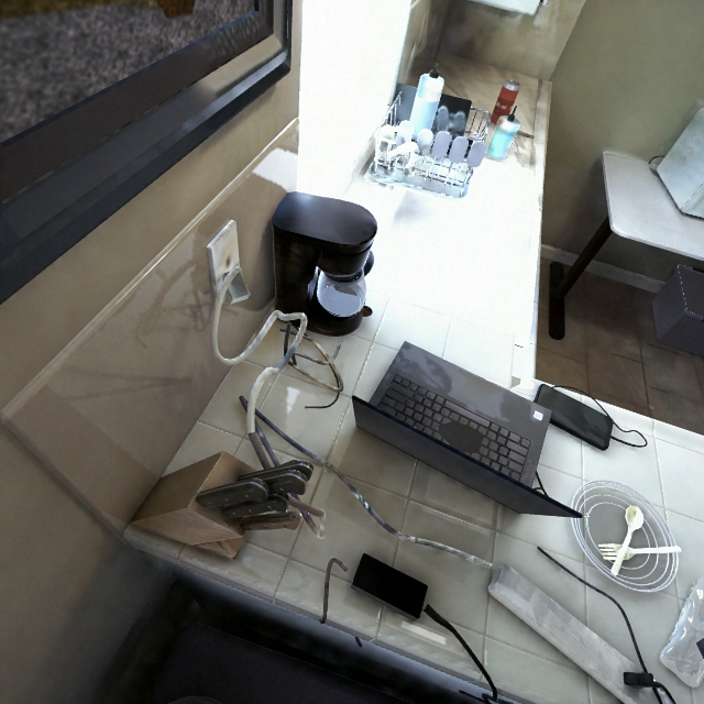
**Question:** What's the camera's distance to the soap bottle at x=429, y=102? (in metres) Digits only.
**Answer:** 1.354

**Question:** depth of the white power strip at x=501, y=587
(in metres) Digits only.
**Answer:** 0.650

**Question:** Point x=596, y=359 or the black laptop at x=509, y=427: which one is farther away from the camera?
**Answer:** point x=596, y=359

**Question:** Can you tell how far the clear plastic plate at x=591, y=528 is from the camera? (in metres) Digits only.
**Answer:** 0.754

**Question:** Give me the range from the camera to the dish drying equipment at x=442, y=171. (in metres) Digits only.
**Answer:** 1.420

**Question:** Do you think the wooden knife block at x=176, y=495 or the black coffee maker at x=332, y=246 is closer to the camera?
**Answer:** wooden knife block

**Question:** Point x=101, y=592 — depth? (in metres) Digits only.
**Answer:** 0.664

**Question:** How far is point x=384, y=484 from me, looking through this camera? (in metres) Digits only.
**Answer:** 0.753

